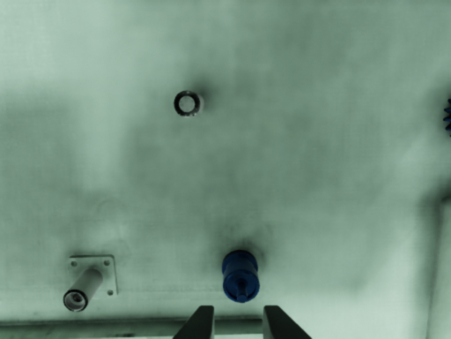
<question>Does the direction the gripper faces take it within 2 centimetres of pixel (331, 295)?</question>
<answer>No.</answer>
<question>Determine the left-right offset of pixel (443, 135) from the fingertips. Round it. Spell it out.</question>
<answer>Right seven centimetres.</answer>
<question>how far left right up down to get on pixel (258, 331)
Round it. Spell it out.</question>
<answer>Right one centimetre, then down two centimetres.</answer>
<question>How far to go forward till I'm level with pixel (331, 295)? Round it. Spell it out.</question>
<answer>Three centimetres.</answer>
